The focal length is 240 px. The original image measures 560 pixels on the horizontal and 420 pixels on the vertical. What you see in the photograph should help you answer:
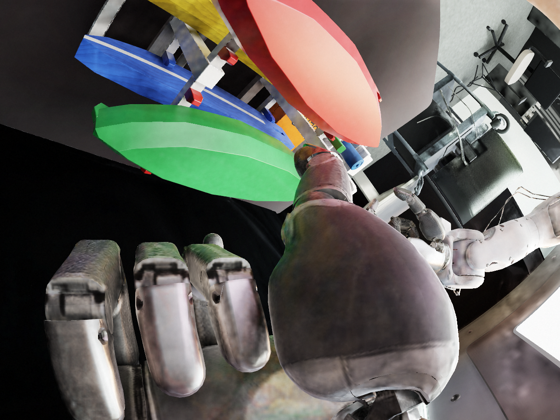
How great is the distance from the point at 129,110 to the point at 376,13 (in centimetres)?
36.8

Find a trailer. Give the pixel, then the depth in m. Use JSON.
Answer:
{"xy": [201, 71], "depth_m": 0.109}

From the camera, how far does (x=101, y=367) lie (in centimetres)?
3.1

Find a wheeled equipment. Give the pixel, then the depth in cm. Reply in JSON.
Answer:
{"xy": [465, 185], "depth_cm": 115.7}

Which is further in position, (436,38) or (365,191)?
(365,191)

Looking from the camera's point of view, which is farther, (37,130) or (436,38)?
(436,38)

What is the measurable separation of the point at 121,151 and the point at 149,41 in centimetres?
18.3

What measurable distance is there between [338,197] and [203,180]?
0.324ft

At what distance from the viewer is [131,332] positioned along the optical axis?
6.3 cm

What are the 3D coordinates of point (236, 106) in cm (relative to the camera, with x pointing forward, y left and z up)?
(21.0, 4.1, 9.6)

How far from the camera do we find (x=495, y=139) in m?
1.071

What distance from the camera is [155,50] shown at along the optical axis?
0.173 metres

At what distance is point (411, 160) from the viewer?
140.9cm

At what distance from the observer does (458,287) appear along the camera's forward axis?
1.162 feet

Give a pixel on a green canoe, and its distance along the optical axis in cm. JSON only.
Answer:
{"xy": [231, 144], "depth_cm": 14.1}

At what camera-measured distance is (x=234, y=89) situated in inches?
11.85

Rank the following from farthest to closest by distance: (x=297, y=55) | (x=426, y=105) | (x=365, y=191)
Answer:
(x=365, y=191) → (x=426, y=105) → (x=297, y=55)

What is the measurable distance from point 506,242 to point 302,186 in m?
0.464

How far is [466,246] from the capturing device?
34.7 centimetres

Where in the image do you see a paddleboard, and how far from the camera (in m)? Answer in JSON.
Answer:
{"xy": [140, 71], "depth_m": 0.116}

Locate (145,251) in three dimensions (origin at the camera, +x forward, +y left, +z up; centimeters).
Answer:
(6.3, 3.9, -1.2)

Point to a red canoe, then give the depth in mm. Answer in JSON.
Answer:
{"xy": [281, 43], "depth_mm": 90}
